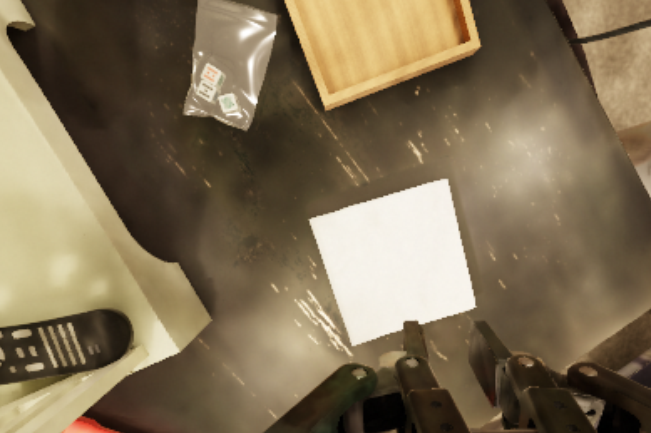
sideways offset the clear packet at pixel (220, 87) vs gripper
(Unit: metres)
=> 0.188 left
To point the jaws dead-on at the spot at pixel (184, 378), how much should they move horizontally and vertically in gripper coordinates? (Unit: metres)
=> 0.269 left and 0.173 down
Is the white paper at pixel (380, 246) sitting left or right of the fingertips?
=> left
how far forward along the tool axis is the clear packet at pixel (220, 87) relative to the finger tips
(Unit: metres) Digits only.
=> 0.247
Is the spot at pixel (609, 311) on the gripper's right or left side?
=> right
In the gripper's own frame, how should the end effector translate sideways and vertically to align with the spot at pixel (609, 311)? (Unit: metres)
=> 0.278 right and 0.102 down
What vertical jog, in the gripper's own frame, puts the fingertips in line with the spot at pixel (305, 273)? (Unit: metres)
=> 0.041 down
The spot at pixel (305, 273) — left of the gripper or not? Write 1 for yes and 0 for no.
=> 1
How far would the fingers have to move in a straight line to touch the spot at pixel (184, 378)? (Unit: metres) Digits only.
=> 0.405
